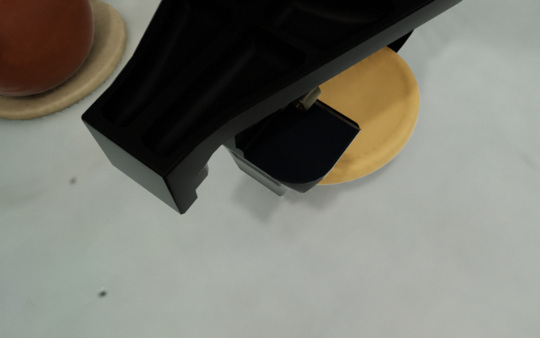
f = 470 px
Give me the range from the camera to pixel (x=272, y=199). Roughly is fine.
About 9 inches

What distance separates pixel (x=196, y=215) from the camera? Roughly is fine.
About 9 inches

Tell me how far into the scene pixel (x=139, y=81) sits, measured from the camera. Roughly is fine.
About 4 inches

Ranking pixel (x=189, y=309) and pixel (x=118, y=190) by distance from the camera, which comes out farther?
Pixel (x=118, y=190)

